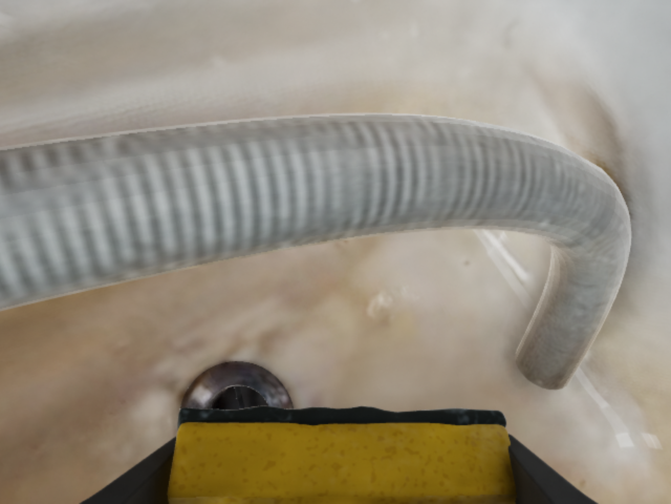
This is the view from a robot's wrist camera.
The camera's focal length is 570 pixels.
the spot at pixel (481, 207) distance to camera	121 mm
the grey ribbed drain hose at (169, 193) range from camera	92 mm
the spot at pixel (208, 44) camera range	139 mm
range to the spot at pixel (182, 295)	292 mm
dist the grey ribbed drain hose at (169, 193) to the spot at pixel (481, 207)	65 mm
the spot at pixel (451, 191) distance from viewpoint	114 mm
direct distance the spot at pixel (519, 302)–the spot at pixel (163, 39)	216 mm
